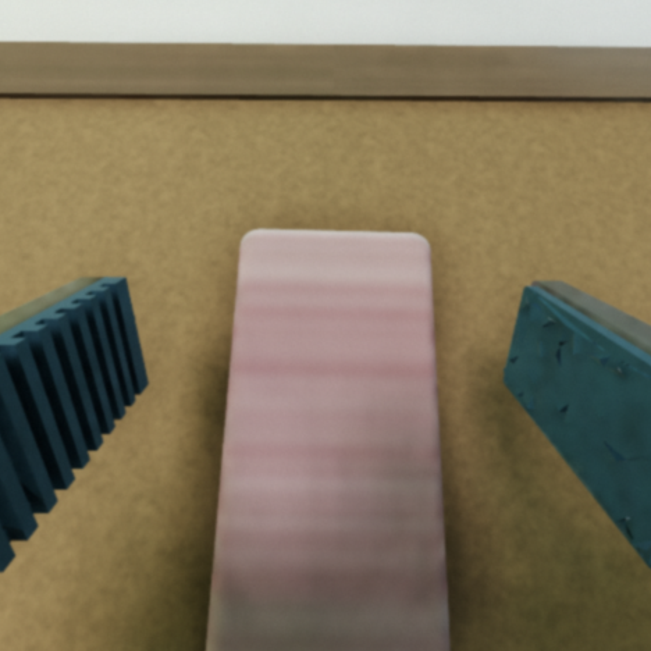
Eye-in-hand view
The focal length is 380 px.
[request] Calculate the distance from the eraser @ <305, 331> to the surface at <163, 181>.
[reply] Estimated: 9 cm.
[request] In this image, which is closer: the eraser @ <305, 331> or the surface at <548, 252>?
[reply] That's the eraser @ <305, 331>.
[request] What depth would a depth sensor at the camera report for the surface at <163, 181>?
[reply] Roughly 14 cm.
